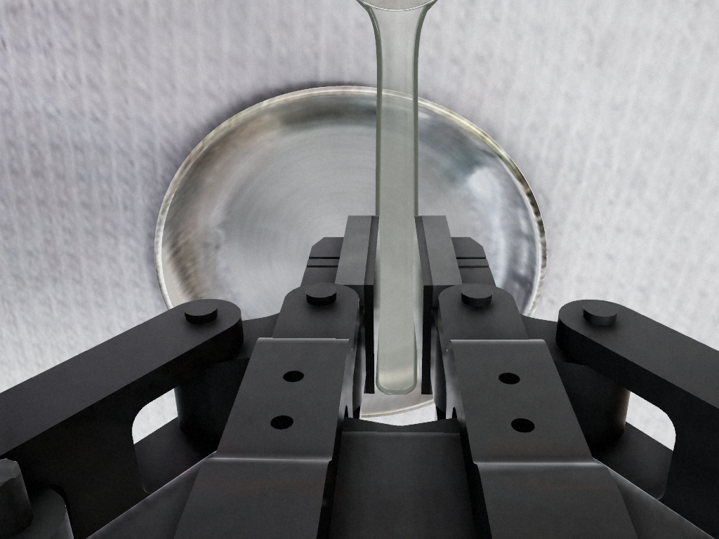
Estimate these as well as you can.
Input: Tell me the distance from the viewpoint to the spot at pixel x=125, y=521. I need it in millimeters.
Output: 74
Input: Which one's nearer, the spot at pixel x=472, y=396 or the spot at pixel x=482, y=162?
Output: spot at pixel x=472, y=396
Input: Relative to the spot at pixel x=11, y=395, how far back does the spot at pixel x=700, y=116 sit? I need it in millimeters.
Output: 146
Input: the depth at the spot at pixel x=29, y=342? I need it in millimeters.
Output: 300
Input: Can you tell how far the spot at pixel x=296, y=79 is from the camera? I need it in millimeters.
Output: 236
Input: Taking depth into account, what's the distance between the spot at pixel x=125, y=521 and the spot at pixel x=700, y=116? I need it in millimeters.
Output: 227
